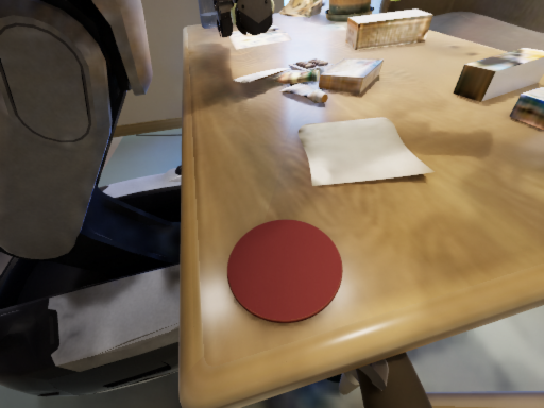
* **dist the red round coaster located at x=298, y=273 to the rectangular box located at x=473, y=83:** 38.4 cm
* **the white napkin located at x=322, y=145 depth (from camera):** 30.4 cm
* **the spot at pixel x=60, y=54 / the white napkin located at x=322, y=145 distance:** 36.4 cm
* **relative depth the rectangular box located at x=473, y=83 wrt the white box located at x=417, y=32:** -20.7 cm
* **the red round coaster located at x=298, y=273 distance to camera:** 18.7 cm
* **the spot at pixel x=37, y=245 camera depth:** 52.8 cm
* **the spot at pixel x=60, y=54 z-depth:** 33.0 cm
